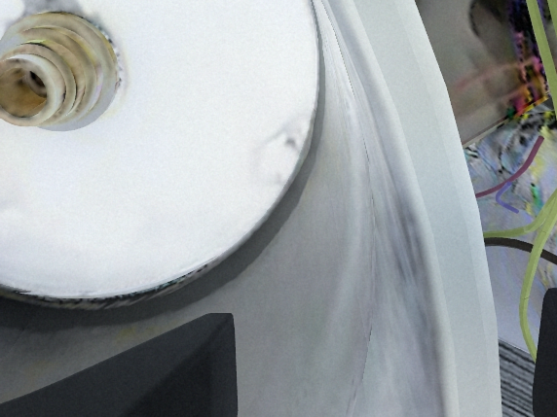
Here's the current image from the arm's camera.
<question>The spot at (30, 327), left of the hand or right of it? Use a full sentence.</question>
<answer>The side of the gripper that the spot at (30, 327) is on is the left.</answer>
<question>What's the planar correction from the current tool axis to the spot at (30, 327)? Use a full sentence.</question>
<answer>The in-plane displacement from the gripper axis to the spot at (30, 327) amounts to 88 mm to the left and 63 mm down.</answer>
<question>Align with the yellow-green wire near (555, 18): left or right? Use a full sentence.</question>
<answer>Relative to the gripper, the yellow-green wire near (555, 18) is on the right.</answer>
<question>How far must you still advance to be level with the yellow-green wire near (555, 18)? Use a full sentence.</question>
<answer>Along where the gripper points, the separation between its tips and the yellow-green wire near (555, 18) is 165 mm.</answer>
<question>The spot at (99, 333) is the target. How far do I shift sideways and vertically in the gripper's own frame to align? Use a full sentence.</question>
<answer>To center the spot at (99, 333) on the tool axis, the gripper moves 68 mm to the left and 63 mm down.</answer>
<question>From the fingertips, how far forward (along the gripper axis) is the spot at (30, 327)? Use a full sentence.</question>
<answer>Counting only the direction the gripper points, the spot at (30, 327) is ahead of the jaw tips by 114 mm.</answer>
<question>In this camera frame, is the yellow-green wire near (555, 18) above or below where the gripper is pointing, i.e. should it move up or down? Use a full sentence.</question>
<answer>Seen from the hand camera, aiming at the yellow-green wire near (555, 18) calls for a shift up.</answer>
